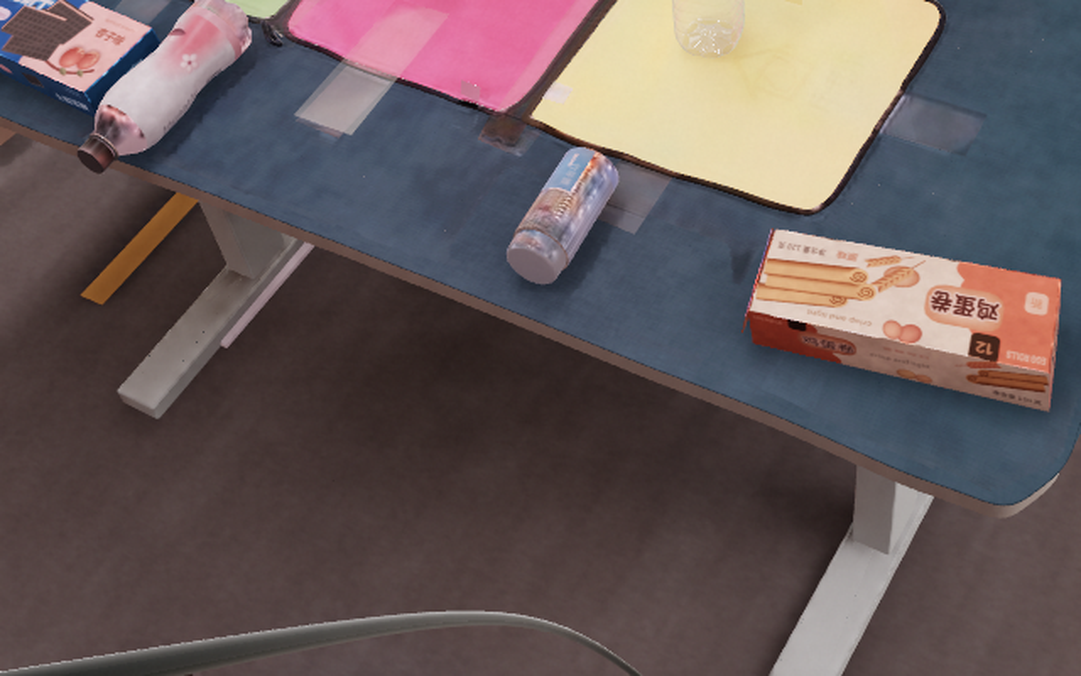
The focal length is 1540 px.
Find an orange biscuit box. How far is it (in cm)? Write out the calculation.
Pixel: (1002, 311)
Endpoints: (757, 276), (1055, 345)
Span in pixels = sqrt((1055 - 757)^2 + (345 - 276)^2) = 306 px
Real span: about 22.9 cm
Distance = focal length * real span / span in pixels = 1540 * 22.9 / 306 = 115.2 cm
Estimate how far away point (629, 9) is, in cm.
149.0
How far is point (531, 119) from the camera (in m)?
1.417
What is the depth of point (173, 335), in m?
2.236
